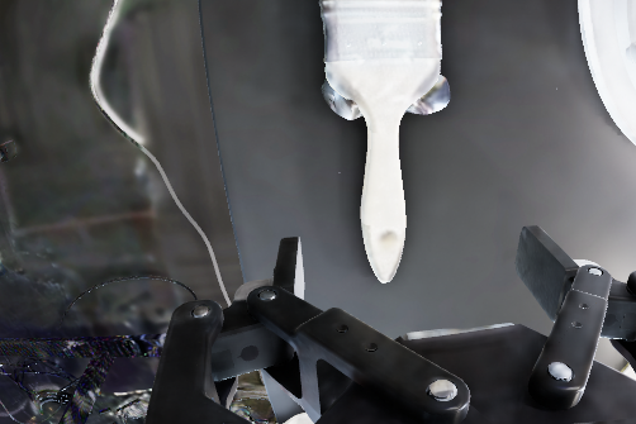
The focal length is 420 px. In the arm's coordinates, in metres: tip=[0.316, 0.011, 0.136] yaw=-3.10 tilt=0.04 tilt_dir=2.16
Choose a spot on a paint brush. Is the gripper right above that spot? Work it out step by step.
Paint brush: at (394, 33)
Going straight down, the gripper lands at: (386, 194)
Error right in the image ~ 0.003 m
Error up in the image ~ 0.083 m
Image right, in the arm's axes = (cos(yaw), sin(yaw)) = (cos(-3.10), sin(-3.10)) = (-0.999, -0.042)
Image up, in the arm's axes = (-sin(yaw), cos(yaw)) = (0.042, -0.999)
Move = error right * image right + error up * image up = 0.003 * (-0.999, -0.042) + 0.083 * (0.042, -0.999) = (0.000, -0.083) m
Goal = tip + move = (0.316, 0.011) + (0.000, -0.083) = (0.316, -0.072) m
Distance to move = sqrt(0.000**2 + (-0.083)**2) = 0.083 m
Lined up (within 0.02 m)? 0.083 >= 0.02, so no
